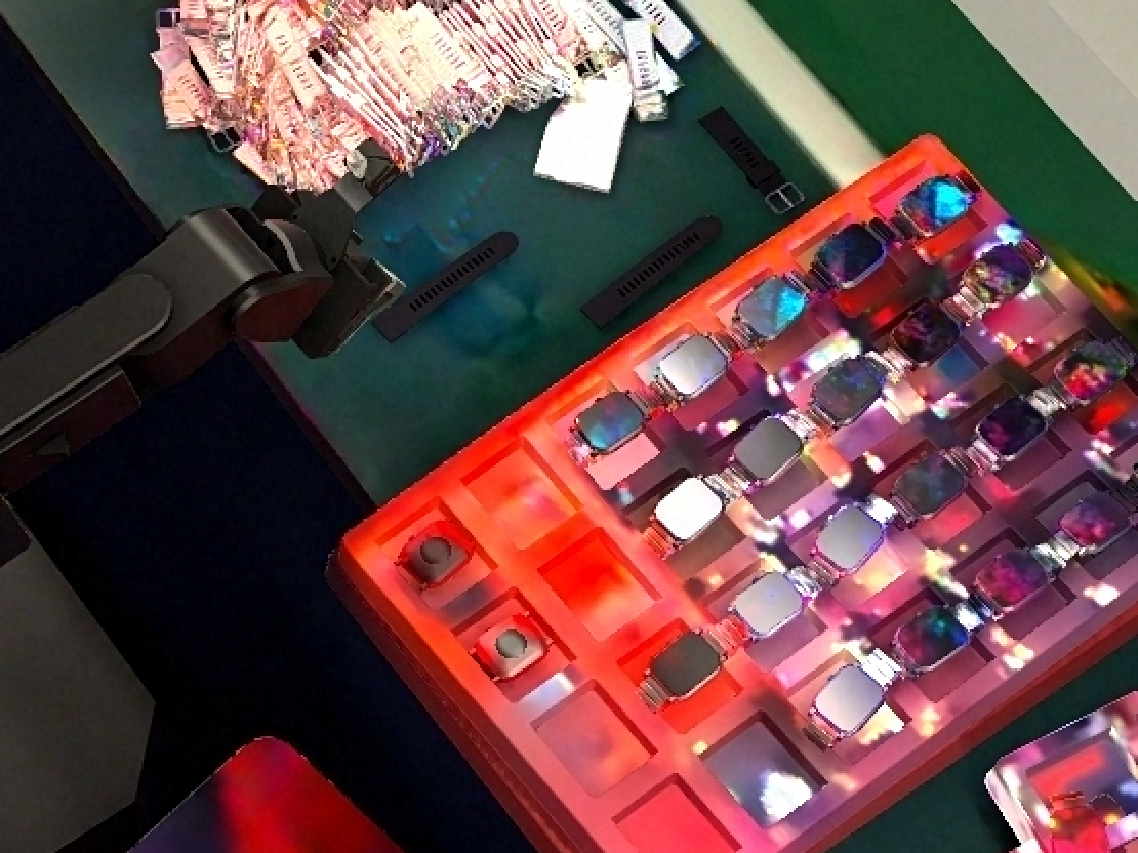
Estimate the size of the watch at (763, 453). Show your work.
True span ≈ 7.1 cm
Endpoints: (730, 487), (803, 414)
Apparent span = √((803 − 730)² + (487 − 414)²) = 103 px
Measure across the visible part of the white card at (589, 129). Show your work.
True span ≈ 5.4 cm
Endpoints: (549, 120), (623, 138)
Apparent span = √((623 − 549)² + (138 − 120)²) = 76 px
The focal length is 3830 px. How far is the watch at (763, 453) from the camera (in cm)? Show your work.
Depth = focal length × true span / apparent span = 3830 × 7.1 / 103 = 264.0 cm
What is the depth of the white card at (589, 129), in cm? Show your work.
Depth = focal length × true span / apparent span = 3830 × 5.4 / 76 = 272.1 cm
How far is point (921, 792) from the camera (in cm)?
249.0
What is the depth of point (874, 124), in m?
2.733
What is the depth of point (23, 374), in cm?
234.0
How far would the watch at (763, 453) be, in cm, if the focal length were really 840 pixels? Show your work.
Depth = focal length × true span / apparent span = 840 × 7.1 / 103 = 57.9 cm
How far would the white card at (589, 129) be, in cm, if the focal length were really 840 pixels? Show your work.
Depth = focal length × true span / apparent span = 840 × 5.4 / 76 = 59.7 cm
